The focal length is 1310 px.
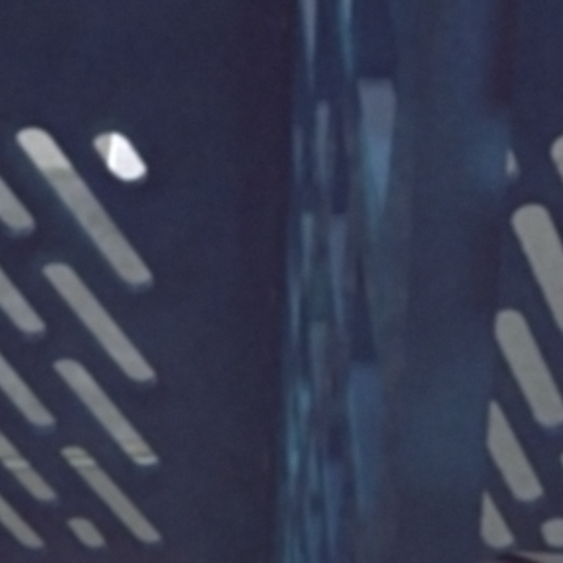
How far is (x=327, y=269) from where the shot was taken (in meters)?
0.109

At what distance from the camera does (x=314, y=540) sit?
0.128 meters

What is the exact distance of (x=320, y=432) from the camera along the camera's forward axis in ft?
0.384

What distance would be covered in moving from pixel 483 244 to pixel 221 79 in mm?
114

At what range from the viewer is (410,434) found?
61 millimetres

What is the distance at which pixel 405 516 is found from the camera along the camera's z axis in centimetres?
6.2

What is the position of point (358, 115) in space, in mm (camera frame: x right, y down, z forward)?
(5, -11, 87)

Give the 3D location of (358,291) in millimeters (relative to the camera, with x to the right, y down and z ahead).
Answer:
(5, 1, 89)

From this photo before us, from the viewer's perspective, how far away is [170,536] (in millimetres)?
226

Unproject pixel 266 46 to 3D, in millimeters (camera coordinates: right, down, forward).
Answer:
(-2, -29, 166)

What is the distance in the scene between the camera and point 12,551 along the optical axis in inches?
8.93

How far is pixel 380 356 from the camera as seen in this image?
7.5 cm

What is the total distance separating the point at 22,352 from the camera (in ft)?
0.647
